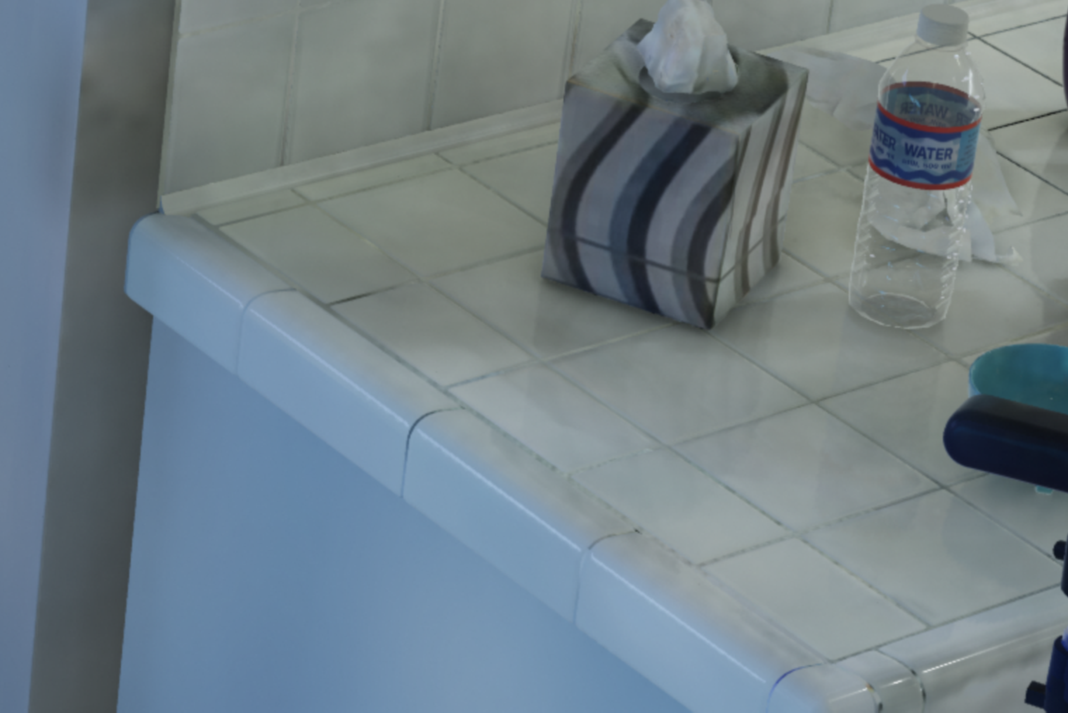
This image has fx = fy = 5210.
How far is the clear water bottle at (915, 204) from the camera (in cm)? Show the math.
Actual size ≈ 17.7 cm
Edge pixels: (897, 327), (940, 45)
Size in pixels = sqrt((940 - 897)^2 + (327 - 45)^2) = 285 px
Distance from the camera = focal length * actual size / size in pixels = 5210 * 17.7 / 285 = 323.6 cm
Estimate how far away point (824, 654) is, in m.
2.755
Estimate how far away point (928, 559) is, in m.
2.859
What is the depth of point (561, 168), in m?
3.071
